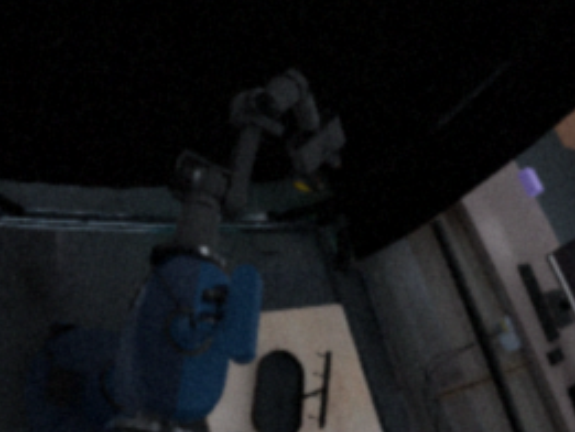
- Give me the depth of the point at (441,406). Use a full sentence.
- From the lens, the point at (441,406) is about 2.55 m away.
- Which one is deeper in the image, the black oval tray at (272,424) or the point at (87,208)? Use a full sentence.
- Between the black oval tray at (272,424) and the point at (87,208), the one that lies farther from the camera is the point at (87,208).
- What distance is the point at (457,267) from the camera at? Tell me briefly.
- The point at (457,267) sits 2.04 m from the camera.
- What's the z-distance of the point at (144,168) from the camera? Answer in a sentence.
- The camera's distance to the point at (144,168) comes out to 2.15 m.
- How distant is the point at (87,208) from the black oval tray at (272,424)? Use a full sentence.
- In the real scene, the black oval tray at (272,424) and the point at (87,208) are separated by 1.30 m, point to point.
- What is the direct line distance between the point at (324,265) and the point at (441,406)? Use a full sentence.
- The distance separating the point at (324,265) and the point at (441,406) is roughly 1.06 m.
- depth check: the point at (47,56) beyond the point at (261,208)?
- No
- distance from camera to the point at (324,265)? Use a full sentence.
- The z-distance from the camera to the point at (324,265) is 2.65 m.
